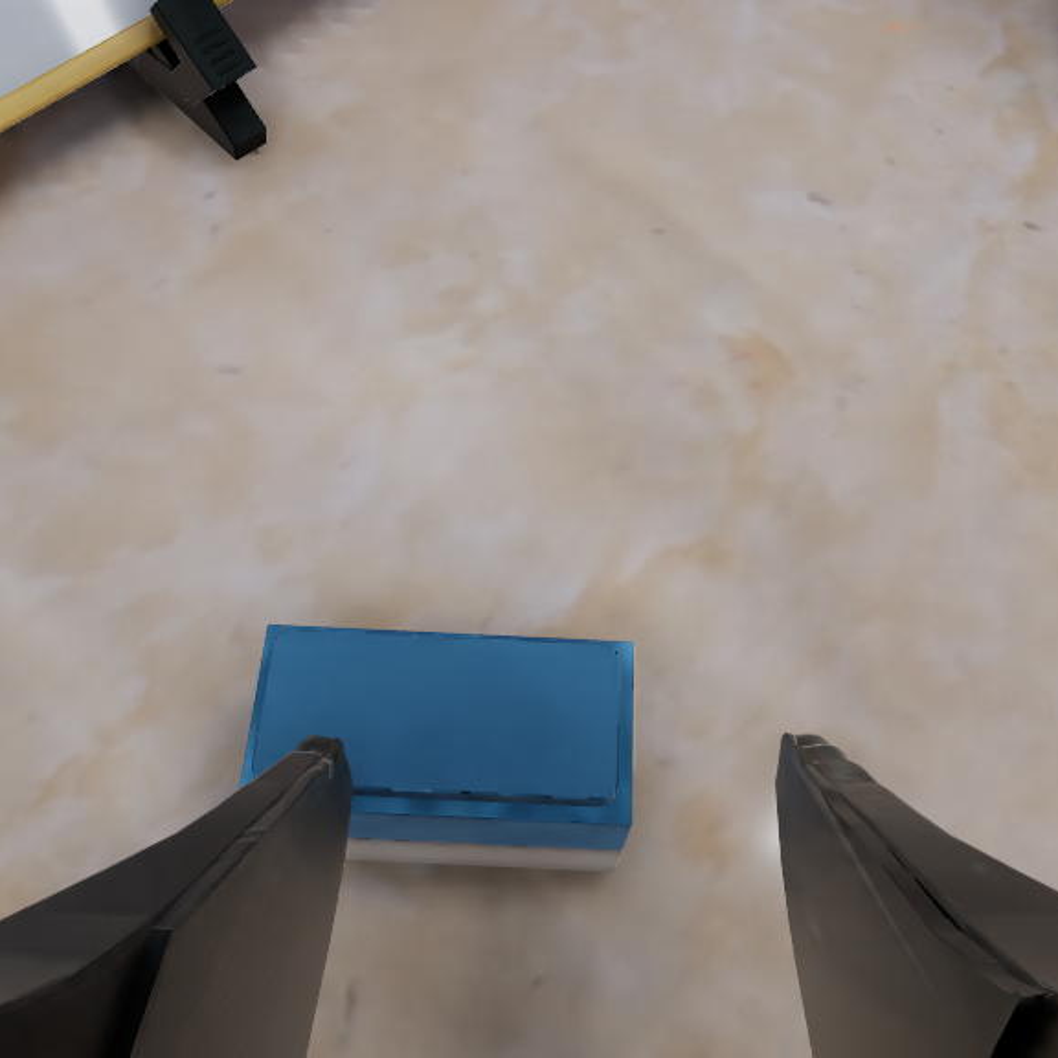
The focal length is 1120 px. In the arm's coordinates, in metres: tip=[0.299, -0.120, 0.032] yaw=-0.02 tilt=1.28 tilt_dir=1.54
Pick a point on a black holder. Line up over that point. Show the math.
Black holder: at (190, 26)
Going straight down, the gripper lands at: (551, 874)
Offset right in the picture ≈ -0.090 m
Offset up in the picture ≈ 0.190 m
Picture right, in the arm's axes = (cos(yaw), sin(yaw)) = (cos(-0.02), sin(-0.02)) = (1.000, -0.020)
Picture up, in the arm's axes = (-sin(yaw), cos(yaw)) = (0.020, 1.000)
Move = offset right × picture right + offset up × picture up = -0.090 × (1.000, -0.020) + 0.190 × (0.020, 1.000) = (-0.086, 0.192) m
New position = tip + move = (0.299, -0.120) + (-0.086, 0.192) = (0.213, 0.072) m
Length of the move = √((-0.086)² + 0.192²) = 0.210 m
Lined up before the move (within 0.02 m)? 0.210 ≥ 0.02, so no
